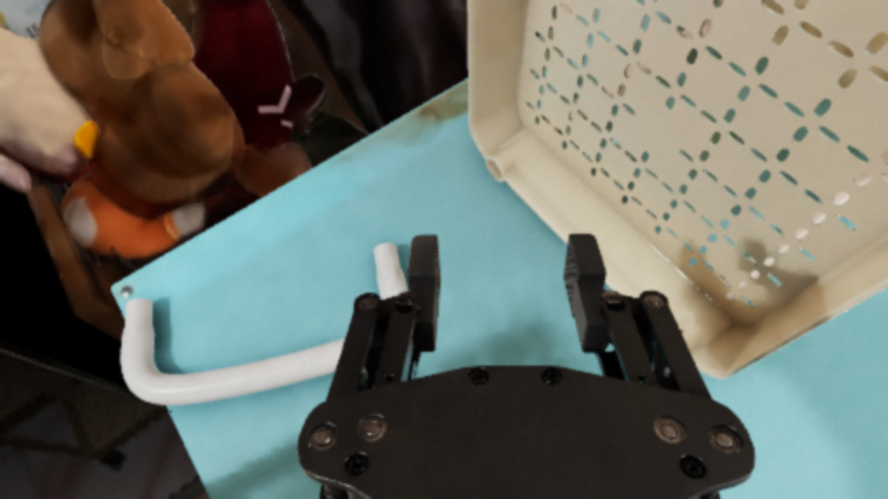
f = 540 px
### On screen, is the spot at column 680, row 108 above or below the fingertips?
Above

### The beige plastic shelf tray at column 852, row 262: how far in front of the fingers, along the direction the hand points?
74 mm

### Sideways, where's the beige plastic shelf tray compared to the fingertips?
Right 174 mm

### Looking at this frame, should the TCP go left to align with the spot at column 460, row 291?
Yes

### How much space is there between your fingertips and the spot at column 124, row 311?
361 mm

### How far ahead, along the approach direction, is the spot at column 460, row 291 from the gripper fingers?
165 mm

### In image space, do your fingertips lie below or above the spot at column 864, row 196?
Below

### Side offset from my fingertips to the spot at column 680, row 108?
Right 105 mm

